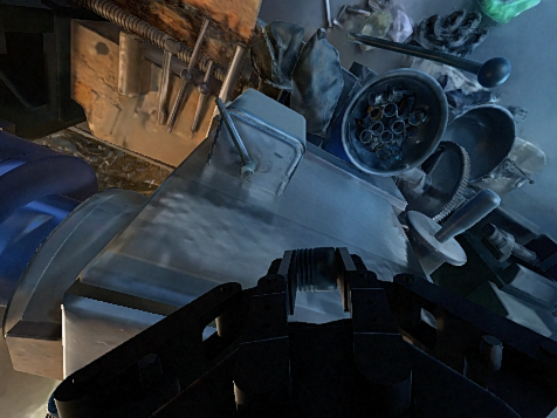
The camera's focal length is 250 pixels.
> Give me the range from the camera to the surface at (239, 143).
27.4 centimetres
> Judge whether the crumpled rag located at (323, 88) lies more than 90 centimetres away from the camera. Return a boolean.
False
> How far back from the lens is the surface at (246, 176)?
28.6 centimetres
